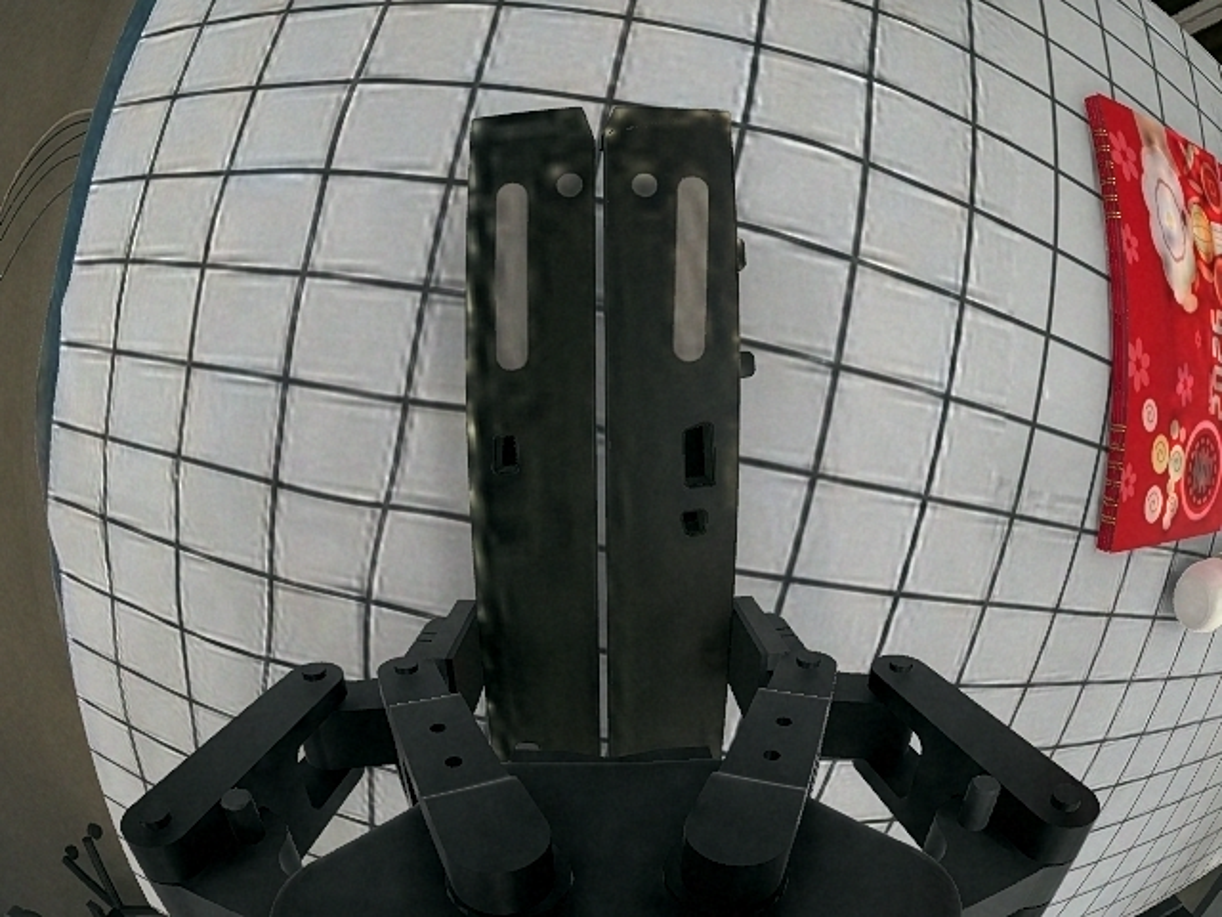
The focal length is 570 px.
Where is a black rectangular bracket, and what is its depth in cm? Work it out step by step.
Location: (680, 191)
Endpoints: (605, 433), (738, 431)
Size in pixels = √((738 − 605)² + (433 − 431)²) = 133 px
Real size ≈ 3.1 cm
Depth = focal length × real size ÷ size in pixels = 570 × 3.1 ÷ 133 = 13.3 cm
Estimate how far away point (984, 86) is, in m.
0.17
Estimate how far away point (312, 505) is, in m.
0.18
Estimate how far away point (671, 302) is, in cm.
12.6
